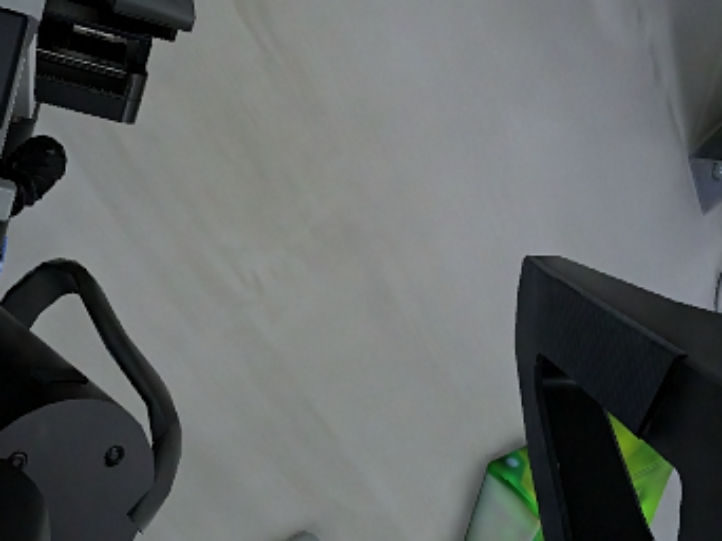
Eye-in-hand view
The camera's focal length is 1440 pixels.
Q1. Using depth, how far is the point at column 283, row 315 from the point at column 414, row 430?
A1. 169 mm

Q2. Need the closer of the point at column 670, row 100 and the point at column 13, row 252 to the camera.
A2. The point at column 13, row 252

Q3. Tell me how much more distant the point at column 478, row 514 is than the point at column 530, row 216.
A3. 134 mm

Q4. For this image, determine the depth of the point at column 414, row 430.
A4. 882 mm

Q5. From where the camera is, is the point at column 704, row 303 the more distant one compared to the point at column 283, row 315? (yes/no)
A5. Yes

